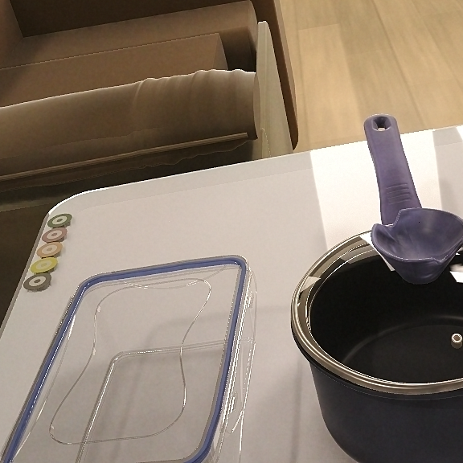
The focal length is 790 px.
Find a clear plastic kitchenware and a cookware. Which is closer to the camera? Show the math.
Clear plastic kitchenware: pixel (137, 370), depth ≈ 49.7 cm
Cookware: pixel (412, 333), depth ≈ 44.8 cm
Comparison: 44.8 < 49.7
Answer: cookware
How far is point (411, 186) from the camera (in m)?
0.599
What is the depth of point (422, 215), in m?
0.490
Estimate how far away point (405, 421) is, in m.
0.447
